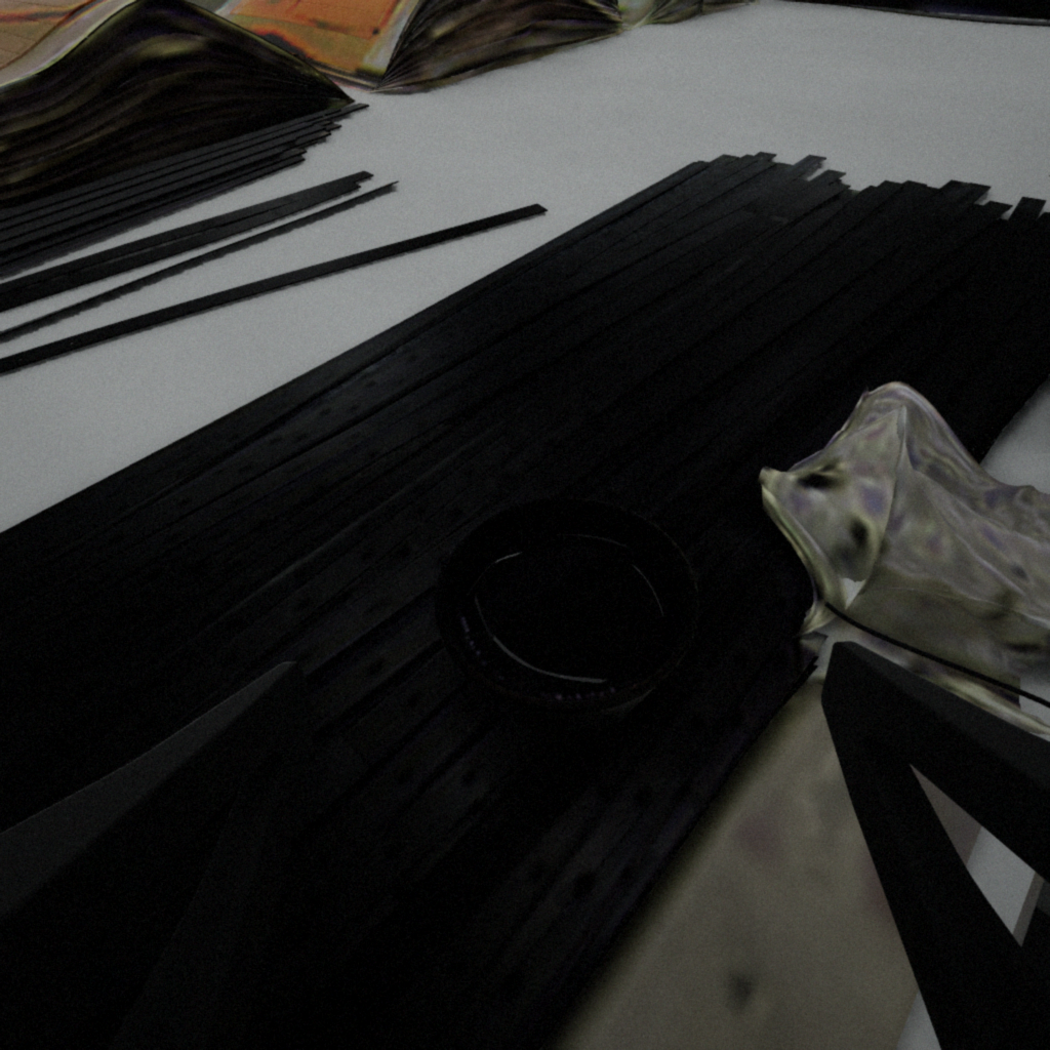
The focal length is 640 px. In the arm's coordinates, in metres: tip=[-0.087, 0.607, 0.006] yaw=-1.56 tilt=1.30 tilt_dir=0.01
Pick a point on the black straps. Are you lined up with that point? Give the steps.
Black straps: at (317, 653)
Where the gripper would land if it went straight down: (565, 815)
Error right in the image ~ -0.072 m
Error up in the image ~ 0.049 m
Image right, in the arm's axes = (cos(yaw), sin(yaw)) = (cos(-1.56), sin(-1.56)) = (0.011, -1.000)
Image up, in the arm's axes = (-sin(yaw), cos(yaw)) = (1.000, 0.011)
Move = error right * image right + error up * image up = -0.072 * (0.011, -1.000) + 0.049 * (1.000, 0.011) = (0.048, 0.073) m
Target = tip + move = (-0.087, 0.607) + (0.048, 0.073) = (-0.039, 0.680) m
Distance to move = sqrt(0.048**2 + 0.073**2) = 0.087 m
Lined up (within 0.02 m)? 0.087 >= 0.02, so no
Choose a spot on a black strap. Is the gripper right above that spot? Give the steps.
Black strap: at (132, 322)
Where the gripper would land if it went straight down: (565, 815)
Error right in the image ~ -0.229 m
Error up in the image ~ 0.273 m
Image right, in the arm's axes = (cos(yaw), sin(yaw)) = (cos(-1.56), sin(-1.56)) = (0.011, -1.000)
Image up, in the arm's axes = (-sin(yaw), cos(yaw)) = (1.000, 0.011)
Move = error right * image right + error up * image up = -0.229 * (0.011, -1.000) + 0.273 * (1.000, 0.011) = (0.270, 0.232) m
Target = tip + move = (-0.087, 0.607) + (0.270, 0.232) = (0.183, 0.839) m
Distance to move = sqrt(0.270**2 + 0.232**2) = 0.356 m
Lined up (within 0.02 m)? 0.356 >= 0.02, so no
